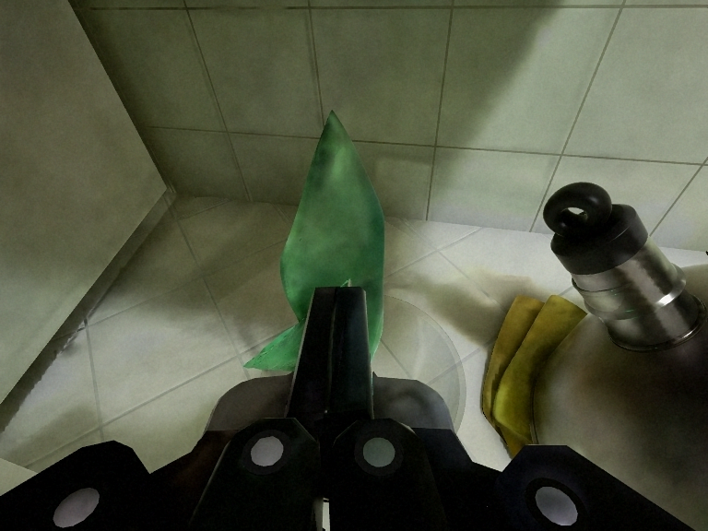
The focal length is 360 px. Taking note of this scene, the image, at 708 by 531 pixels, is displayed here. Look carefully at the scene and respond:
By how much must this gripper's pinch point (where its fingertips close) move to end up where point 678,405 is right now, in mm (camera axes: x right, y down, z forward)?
(140, 45, 64)

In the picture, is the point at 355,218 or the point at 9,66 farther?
the point at 9,66

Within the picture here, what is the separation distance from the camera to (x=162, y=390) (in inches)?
11.51

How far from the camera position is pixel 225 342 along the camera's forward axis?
31.9 cm

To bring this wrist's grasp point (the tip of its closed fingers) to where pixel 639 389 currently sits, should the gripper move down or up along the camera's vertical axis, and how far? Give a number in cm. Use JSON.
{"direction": "down", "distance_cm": 4.3}

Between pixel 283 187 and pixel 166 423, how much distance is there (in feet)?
0.872

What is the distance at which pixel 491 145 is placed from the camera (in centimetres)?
33.1

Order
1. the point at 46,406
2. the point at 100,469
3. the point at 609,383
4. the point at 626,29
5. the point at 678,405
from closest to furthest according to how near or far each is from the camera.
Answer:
the point at 100,469, the point at 678,405, the point at 609,383, the point at 626,29, the point at 46,406

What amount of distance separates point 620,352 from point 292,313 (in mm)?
245

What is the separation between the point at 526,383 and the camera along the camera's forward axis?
0.859 ft

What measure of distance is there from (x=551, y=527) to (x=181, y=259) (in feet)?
1.351

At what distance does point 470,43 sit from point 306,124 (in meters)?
0.162

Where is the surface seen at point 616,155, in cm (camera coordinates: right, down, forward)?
(22.6, -9.5, 31.3)

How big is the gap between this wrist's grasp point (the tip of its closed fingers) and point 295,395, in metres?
0.035

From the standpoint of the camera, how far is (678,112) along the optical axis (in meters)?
0.279

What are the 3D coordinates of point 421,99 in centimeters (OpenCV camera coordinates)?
(5.9, -14.5, 31.5)

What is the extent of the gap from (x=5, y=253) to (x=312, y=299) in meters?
0.298

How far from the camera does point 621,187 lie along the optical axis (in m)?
0.332

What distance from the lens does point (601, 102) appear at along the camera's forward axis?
28.6 centimetres

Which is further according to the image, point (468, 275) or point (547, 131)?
point (468, 275)

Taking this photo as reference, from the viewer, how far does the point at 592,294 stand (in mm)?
170

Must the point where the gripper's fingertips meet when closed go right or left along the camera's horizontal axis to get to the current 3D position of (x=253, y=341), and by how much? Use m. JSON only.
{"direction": "left", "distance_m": 0.084}

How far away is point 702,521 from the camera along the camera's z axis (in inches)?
5.60

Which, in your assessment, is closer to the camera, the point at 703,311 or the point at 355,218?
the point at 355,218

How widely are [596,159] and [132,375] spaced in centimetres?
43.9

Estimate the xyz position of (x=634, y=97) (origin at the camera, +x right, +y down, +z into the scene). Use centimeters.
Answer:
(21.5, -12.9, 27.8)

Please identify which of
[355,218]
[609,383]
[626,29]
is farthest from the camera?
[626,29]
